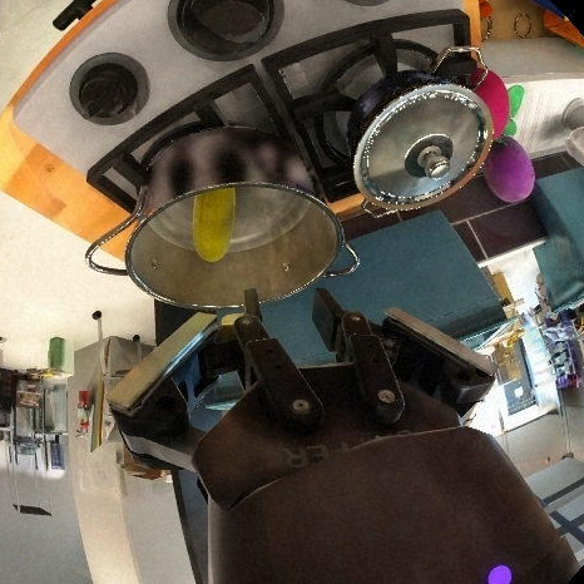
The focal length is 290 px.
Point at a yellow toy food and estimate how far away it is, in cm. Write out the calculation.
Position in the image: (206, 239)
Endpoints: (193, 224), (233, 224)
Apparent size = 233 - 193 = 40 px
Actual size ≈ 2.7 cm
Distance = focal length * actual size / apparent size = 290 * 2.7 / 40 = 19.6 cm
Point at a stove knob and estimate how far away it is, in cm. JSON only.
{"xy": [100, 83], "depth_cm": 10.7}
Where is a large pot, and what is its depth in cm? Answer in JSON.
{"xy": [267, 252], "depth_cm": 23.7}
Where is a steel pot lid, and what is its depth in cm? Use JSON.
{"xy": [402, 147], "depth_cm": 13.0}
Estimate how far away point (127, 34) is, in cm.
9.6
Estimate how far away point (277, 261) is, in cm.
23.0
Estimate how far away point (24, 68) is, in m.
0.389
